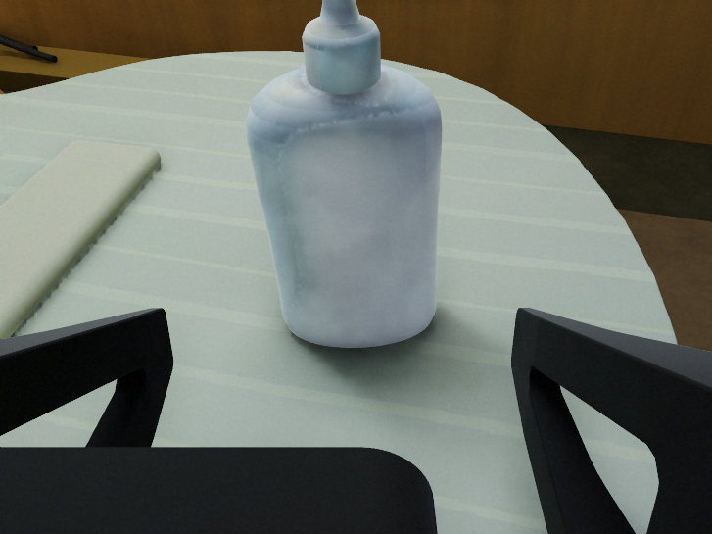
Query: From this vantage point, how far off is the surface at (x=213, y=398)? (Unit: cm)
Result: 16.4 cm
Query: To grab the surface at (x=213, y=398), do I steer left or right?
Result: left
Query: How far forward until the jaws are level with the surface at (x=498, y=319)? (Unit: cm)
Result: 4.8 cm
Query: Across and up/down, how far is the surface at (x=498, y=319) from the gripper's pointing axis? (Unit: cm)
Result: 4.4 cm to the right, then 2.3 cm down
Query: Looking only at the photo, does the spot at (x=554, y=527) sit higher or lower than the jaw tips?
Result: lower
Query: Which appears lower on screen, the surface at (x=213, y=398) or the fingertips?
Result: the surface at (x=213, y=398)
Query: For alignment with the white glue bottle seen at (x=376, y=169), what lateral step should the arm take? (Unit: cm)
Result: 0.7 cm to the right
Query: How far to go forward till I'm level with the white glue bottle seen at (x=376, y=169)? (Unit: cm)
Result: 2.1 cm
